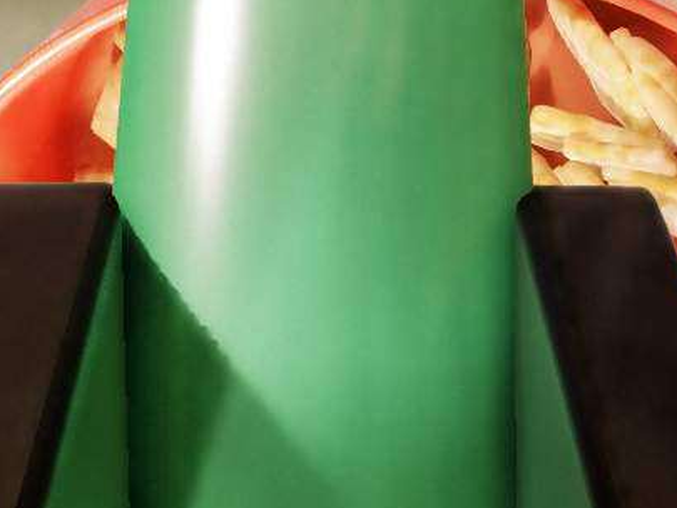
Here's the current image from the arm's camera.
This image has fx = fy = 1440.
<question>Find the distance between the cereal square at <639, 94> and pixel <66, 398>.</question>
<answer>13.7 cm</answer>
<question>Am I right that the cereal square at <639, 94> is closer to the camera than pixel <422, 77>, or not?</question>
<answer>no</answer>
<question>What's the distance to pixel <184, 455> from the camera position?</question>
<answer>6.9 cm</answer>
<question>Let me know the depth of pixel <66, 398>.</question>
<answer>5.6 cm</answer>
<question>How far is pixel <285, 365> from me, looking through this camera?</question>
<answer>6.8 cm</answer>
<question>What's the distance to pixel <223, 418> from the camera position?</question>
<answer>6.9 cm</answer>
